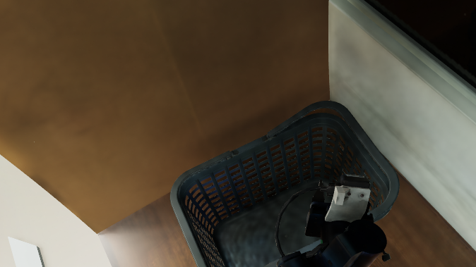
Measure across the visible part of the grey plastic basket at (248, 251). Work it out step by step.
Real size ≈ 43.3 cm
Opposite edges: (189, 247), (374, 144)
Size in the image = √((374 − 189)² + (247 − 144)²) = 212 px
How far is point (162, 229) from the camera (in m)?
1.279
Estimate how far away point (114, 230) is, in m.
1.313
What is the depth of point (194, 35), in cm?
94.2
